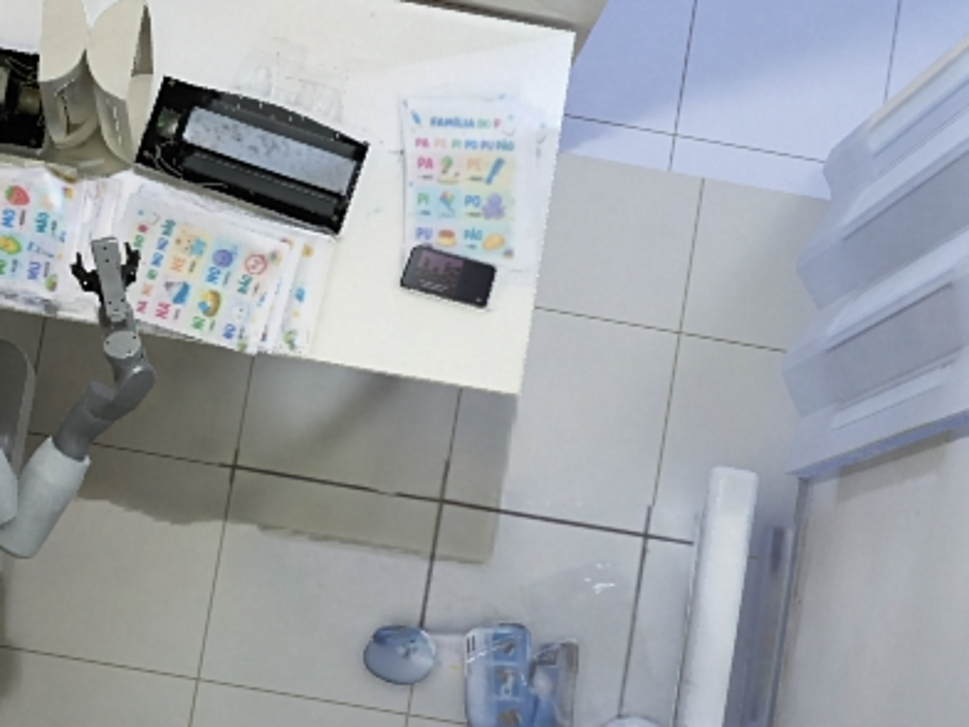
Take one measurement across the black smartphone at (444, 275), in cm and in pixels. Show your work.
True size ≈ 16.0 cm
Opposite edges: (405, 264), (494, 289)
Size in the image = √((494 - 405)² + (289 - 264)²) = 92 px
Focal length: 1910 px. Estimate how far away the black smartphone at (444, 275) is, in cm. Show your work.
Depth = focal length × true size / size in the image = 1910 × 16.0 / 92 = 332.2 cm
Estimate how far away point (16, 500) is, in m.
2.957
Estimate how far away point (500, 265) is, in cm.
331.3
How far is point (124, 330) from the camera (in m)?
2.926
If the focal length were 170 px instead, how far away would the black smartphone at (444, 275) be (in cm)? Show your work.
Depth = focal length × true size / size in the image = 170 × 16.0 / 92 = 29.6 cm
